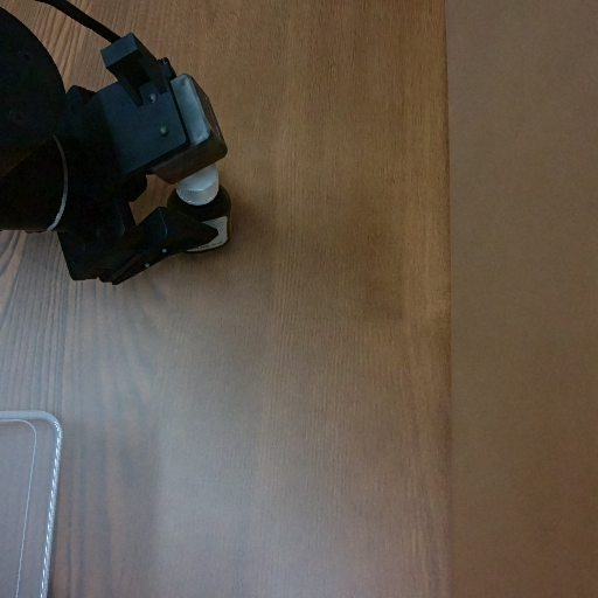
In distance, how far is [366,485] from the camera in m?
0.39

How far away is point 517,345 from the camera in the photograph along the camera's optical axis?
1.086ft

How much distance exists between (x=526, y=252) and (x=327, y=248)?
0.560 feet

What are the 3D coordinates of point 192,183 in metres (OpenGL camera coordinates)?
(-0.070, 0.076, -0.322)

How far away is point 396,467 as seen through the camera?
1.314 ft

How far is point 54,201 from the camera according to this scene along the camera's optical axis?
264mm

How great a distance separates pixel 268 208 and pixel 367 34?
23.3 centimetres

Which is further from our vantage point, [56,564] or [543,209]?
[56,564]

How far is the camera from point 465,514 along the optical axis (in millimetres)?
374

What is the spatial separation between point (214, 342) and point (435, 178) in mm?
267

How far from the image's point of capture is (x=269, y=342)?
0.41 metres

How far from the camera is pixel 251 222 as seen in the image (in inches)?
17.39

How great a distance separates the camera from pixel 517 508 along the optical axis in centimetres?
30.8

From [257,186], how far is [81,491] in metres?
0.29

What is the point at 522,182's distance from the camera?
0.35 metres

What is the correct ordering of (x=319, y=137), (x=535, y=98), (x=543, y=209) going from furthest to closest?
1. (x=319, y=137)
2. (x=535, y=98)
3. (x=543, y=209)

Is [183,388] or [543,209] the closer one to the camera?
[543,209]

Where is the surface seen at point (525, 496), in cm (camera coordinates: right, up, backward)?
(13.9, -12.2, -30.2)

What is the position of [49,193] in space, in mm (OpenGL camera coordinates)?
(-132, 56, -260)

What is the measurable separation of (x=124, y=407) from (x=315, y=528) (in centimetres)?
17.6

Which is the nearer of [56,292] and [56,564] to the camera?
[56,564]

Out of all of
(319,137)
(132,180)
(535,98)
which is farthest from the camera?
(319,137)

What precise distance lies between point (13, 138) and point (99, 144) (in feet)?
0.31
